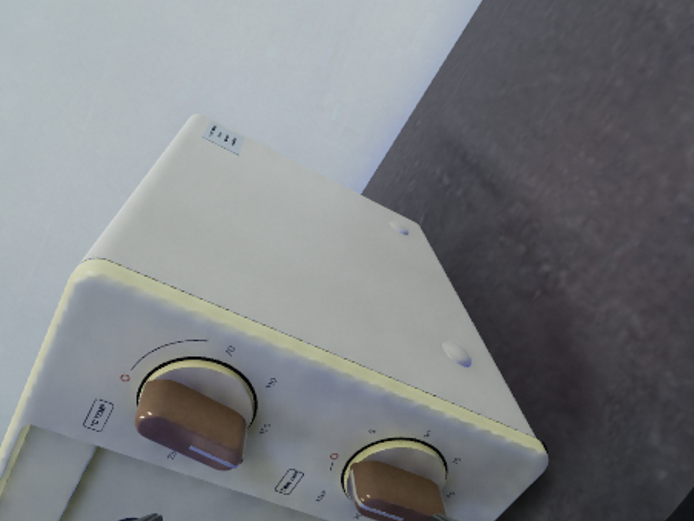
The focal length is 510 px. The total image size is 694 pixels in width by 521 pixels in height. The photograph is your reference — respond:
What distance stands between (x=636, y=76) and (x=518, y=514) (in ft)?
0.748

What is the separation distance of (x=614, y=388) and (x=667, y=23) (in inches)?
7.67

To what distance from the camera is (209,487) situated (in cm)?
19.1

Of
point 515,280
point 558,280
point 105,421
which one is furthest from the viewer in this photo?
point 515,280

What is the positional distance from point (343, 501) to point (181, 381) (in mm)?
80

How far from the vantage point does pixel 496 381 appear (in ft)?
0.724

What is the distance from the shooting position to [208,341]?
0.504 ft

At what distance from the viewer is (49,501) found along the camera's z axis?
0.183 meters

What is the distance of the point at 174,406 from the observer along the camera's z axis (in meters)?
0.150

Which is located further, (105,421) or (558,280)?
(558,280)

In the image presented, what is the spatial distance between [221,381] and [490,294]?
200 mm

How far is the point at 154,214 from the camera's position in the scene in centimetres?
18.0

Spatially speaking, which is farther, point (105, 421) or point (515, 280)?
point (515, 280)

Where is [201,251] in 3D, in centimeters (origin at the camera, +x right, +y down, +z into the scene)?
(-5.3, -0.4, 17.8)

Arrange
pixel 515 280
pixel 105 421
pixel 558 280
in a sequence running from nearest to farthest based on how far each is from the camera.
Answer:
pixel 105 421 → pixel 558 280 → pixel 515 280

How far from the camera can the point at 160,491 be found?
18.9 centimetres

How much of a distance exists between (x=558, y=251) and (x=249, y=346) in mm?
189

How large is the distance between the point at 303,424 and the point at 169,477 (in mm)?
56

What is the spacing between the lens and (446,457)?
18.8 centimetres

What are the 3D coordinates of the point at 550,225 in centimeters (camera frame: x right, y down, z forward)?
(11.0, -2.1, 29.3)

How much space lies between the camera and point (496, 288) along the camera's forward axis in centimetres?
31.2

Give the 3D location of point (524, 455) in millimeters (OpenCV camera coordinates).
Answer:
(61, 69, 192)
